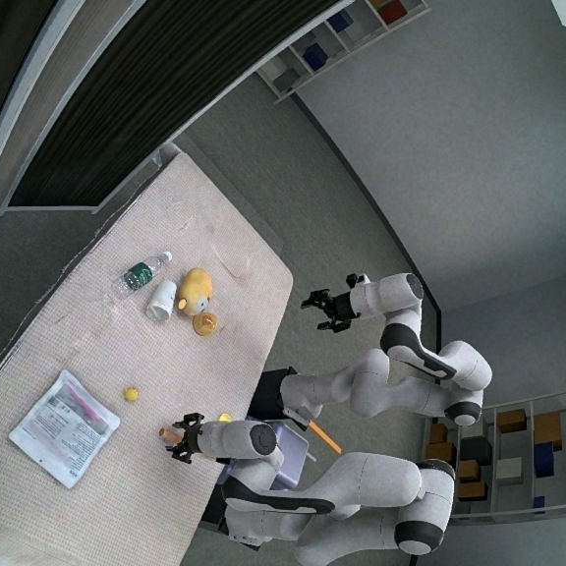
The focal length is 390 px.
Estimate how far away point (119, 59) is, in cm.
89.4
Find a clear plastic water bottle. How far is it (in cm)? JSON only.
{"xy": [127, 282], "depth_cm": 100.3}
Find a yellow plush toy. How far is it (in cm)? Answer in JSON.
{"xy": [199, 284], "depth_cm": 114.5}
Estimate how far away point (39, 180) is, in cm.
138.8
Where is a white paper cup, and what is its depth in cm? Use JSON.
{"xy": [168, 294], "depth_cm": 108.9}
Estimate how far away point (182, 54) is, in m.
0.949
